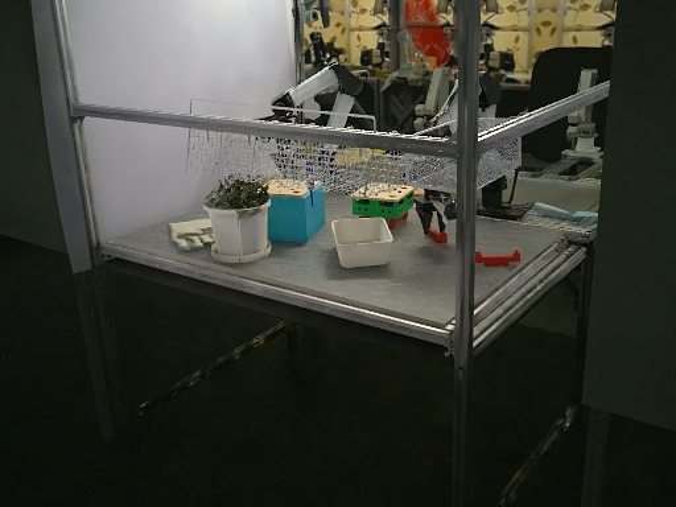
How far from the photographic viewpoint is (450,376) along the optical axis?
9.200ft

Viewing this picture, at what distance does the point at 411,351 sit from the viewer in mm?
1572

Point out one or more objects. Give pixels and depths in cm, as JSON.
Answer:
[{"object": "white plant saucer", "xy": [222, 259], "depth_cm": 191.3}, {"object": "green plant", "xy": [243, 207], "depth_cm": 188.2}, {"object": "green box", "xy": [376, 209], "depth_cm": 209.9}, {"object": "white mesh basket", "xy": [449, 189], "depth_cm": 142.9}, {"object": "white tub", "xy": [374, 243], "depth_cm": 181.5}]

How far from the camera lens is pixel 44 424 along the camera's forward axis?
8.542 feet

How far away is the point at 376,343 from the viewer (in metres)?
1.614

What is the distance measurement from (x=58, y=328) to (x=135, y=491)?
4.481 ft

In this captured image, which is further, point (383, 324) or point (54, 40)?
point (54, 40)

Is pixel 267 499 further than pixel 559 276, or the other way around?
pixel 267 499

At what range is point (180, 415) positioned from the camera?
8.613ft

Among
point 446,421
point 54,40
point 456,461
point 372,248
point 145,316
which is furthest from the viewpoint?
point 145,316

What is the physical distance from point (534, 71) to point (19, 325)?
2756 mm

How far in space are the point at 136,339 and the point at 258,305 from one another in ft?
5.091

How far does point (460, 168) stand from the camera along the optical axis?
1.352 metres

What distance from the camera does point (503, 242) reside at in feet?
6.490

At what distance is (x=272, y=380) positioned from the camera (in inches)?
111.39

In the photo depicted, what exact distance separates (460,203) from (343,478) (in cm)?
119.9

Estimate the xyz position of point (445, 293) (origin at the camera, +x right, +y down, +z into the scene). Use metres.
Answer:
(0.247, 0.093, 1.671)

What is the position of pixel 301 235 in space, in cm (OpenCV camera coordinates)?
(-10.2, -5.0, 203.2)
